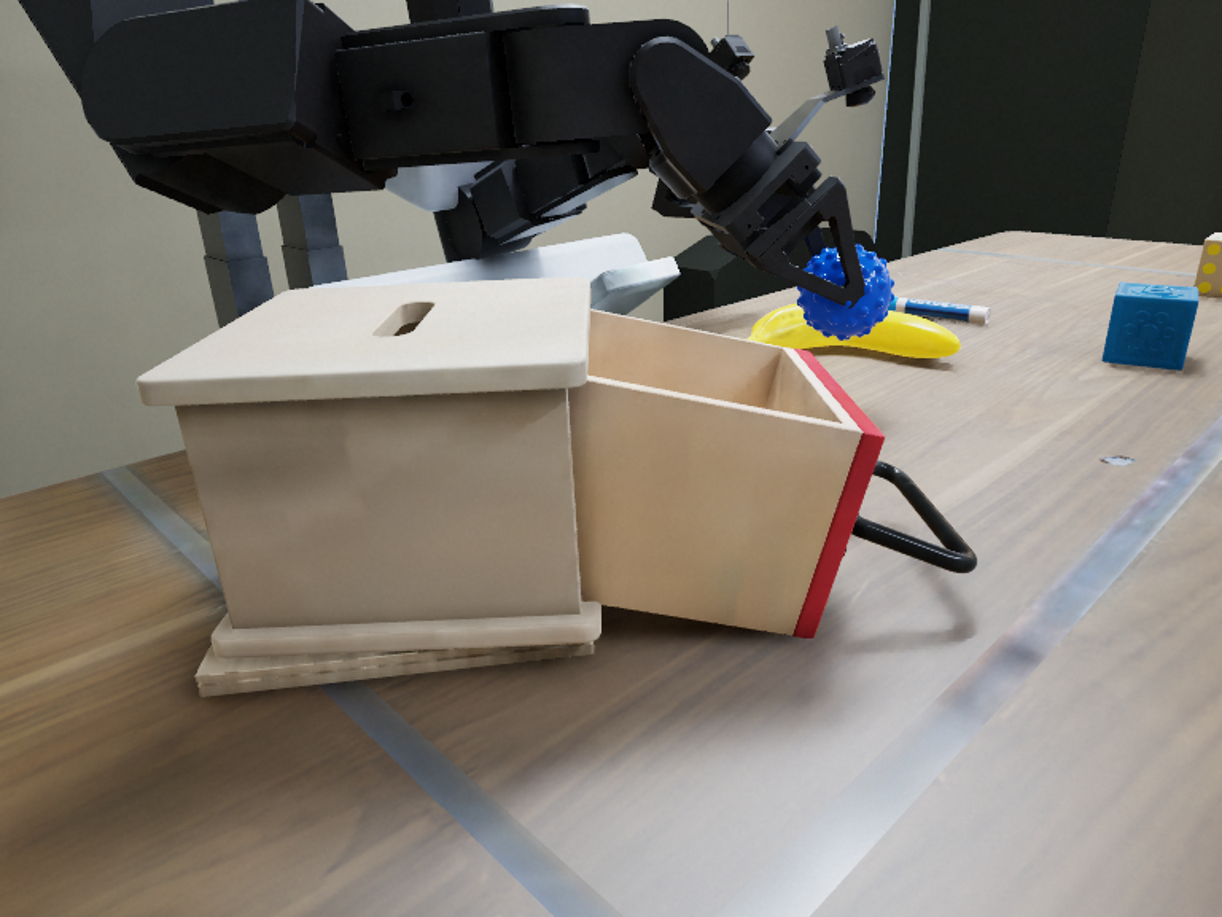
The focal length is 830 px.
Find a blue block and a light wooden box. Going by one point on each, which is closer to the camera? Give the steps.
Blue block: at (1138, 311), depth ≈ 63.2 cm
Light wooden box: at (447, 503), depth ≈ 30.0 cm
Depths: 30.0 < 63.2
Answer: light wooden box
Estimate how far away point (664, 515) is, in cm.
31.3
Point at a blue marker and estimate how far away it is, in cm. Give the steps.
Location: (965, 316)
Edge pixels: (896, 304), (989, 316)
Span in pixels = √((989 - 896)² + (316 - 304)²) = 94 px
Physical span ≈ 8.7 cm
Depth = focal length × physical span / span in pixels = 830 × 8.7 / 94 = 76.8 cm
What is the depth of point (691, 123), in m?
0.465
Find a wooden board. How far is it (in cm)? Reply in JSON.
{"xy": [376, 666], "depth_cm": 31.9}
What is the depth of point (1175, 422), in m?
0.535
